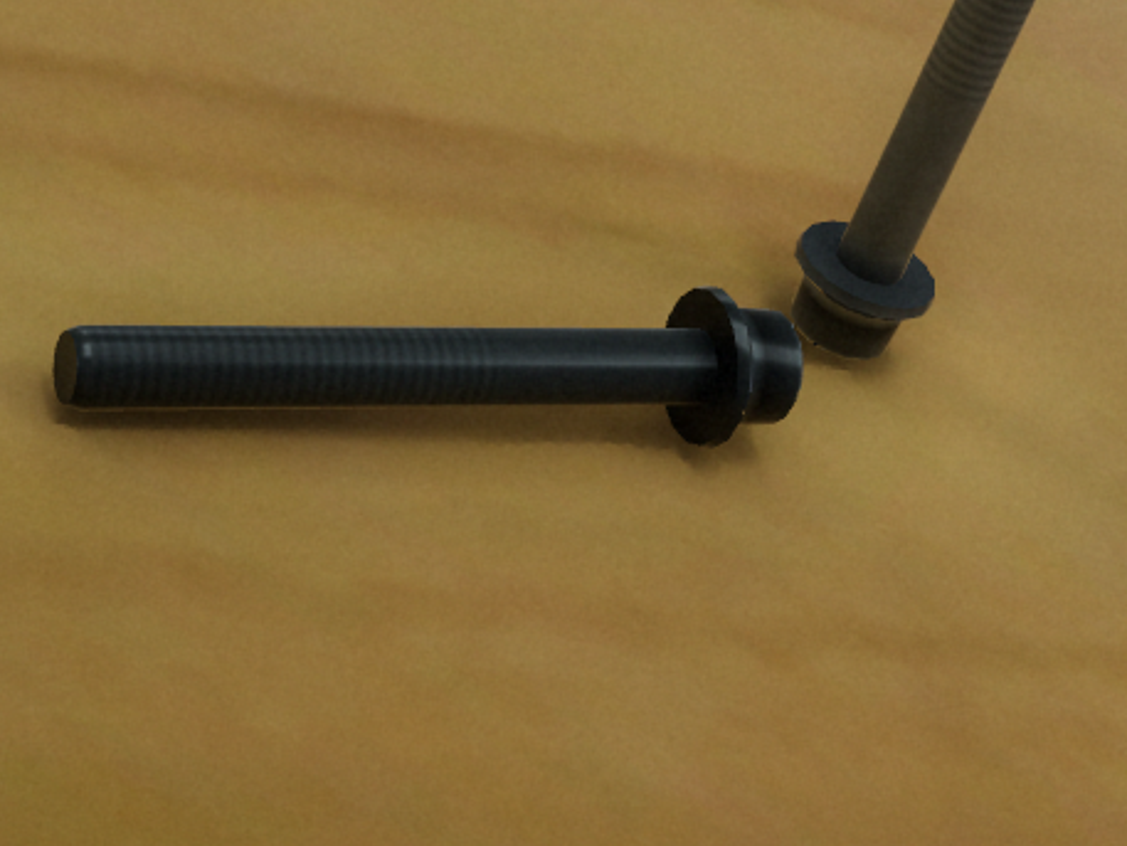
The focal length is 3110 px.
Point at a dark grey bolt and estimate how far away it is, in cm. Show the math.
Location: (708, 371)
Opposite edges: (67, 329), (803, 372)
Apparent size = √((803 - 67)² + (372 - 329)²) = 737 px
Physical size ≈ 5.6 cm
Depth = focal length · physical size / apparent size = 3110 · 5.6 / 737 = 23.6 cm
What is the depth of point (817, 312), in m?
0.253
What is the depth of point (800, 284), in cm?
25.6
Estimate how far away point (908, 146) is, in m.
0.247
